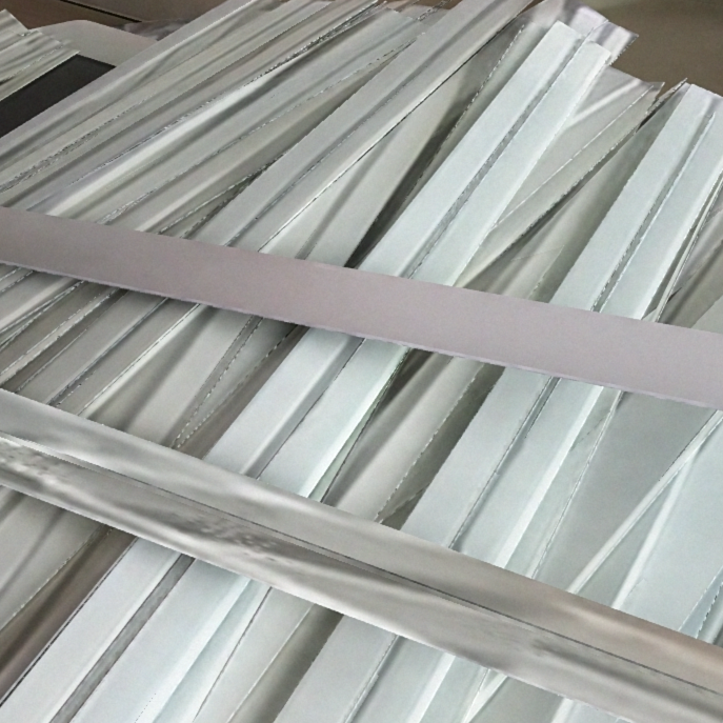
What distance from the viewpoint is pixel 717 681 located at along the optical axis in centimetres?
22.6

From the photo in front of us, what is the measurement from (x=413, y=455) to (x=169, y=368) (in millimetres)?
91

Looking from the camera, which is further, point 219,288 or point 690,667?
point 219,288

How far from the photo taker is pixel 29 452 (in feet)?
1.00

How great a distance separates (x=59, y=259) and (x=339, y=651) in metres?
0.20

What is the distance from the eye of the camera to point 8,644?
0.27 meters

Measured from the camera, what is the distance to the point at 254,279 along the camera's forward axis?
36.2cm

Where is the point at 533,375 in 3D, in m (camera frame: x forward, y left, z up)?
(0.362, -0.064, -0.005)

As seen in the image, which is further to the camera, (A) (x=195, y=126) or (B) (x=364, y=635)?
(A) (x=195, y=126)

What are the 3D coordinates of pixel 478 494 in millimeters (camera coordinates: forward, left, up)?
(323, -39, -44)

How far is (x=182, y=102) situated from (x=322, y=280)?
8.09 inches

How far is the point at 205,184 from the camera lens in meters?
0.44

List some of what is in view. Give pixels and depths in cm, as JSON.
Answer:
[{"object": "long flat strip", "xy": [630, 368], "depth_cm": 30.5}]

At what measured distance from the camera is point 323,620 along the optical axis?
293 mm

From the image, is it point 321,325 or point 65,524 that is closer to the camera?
point 65,524

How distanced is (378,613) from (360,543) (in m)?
0.03

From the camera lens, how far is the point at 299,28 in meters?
0.58

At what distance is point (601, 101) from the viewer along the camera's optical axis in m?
0.49
